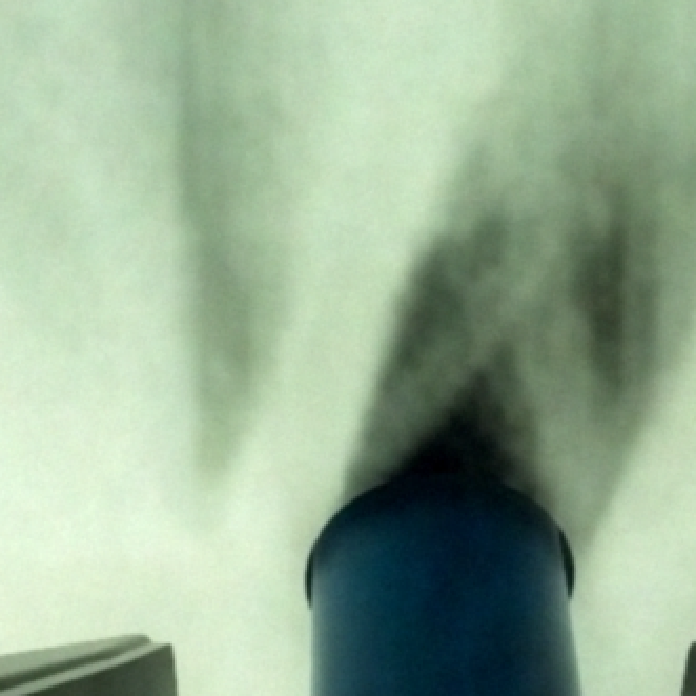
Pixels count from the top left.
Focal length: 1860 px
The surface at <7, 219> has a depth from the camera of 4 inches.
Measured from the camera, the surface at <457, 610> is 4 inches away.
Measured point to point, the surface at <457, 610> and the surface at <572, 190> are 1 inch apart.
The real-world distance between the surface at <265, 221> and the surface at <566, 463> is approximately 1 inch.
